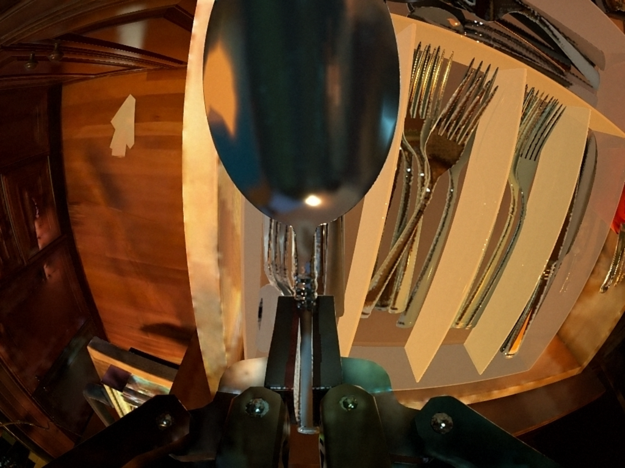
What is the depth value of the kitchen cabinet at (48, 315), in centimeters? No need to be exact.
about 79 centimeters
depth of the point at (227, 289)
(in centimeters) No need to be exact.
about 15 centimeters
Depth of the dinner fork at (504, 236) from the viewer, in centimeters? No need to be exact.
about 18 centimeters
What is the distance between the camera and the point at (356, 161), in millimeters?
about 65 millimeters
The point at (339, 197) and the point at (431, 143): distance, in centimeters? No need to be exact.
about 11 centimeters
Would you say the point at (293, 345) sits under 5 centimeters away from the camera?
no
